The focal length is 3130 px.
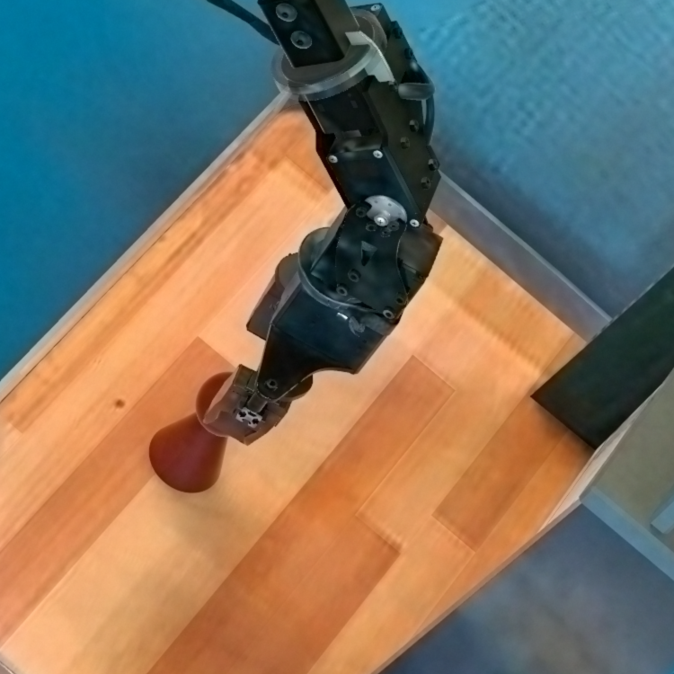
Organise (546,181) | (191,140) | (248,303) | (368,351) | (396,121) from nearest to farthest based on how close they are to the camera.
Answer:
(396,121) < (368,351) < (248,303) < (546,181) < (191,140)

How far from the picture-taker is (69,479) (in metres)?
1.52

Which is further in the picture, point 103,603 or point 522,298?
point 522,298

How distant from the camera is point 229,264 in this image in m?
1.63

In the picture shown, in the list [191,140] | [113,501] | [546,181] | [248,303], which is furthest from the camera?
[191,140]

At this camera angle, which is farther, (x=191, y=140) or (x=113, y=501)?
(x=191, y=140)

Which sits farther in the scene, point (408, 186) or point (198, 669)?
point (198, 669)

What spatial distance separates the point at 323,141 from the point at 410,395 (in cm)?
32.2

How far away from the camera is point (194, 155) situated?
6.191 ft

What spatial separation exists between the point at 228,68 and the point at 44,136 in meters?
0.20

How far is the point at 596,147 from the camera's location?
1.71m

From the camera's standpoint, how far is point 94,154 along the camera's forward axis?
6.399 feet

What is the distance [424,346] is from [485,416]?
4.9cm

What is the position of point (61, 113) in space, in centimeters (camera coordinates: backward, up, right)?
(-194.0, 13.8, -17.0)

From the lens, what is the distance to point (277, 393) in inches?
55.50

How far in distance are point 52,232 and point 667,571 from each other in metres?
0.93

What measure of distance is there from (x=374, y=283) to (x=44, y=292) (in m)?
0.73

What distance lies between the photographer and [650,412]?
1.20 metres

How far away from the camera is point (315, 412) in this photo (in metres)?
1.60

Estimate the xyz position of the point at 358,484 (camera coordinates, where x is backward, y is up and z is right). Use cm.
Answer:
(-158.8, -7.5, 1.1)

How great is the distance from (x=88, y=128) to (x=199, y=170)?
0.09 meters

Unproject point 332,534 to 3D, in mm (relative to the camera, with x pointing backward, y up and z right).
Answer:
(-1565, -99, -2)

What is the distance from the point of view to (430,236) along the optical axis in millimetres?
1387
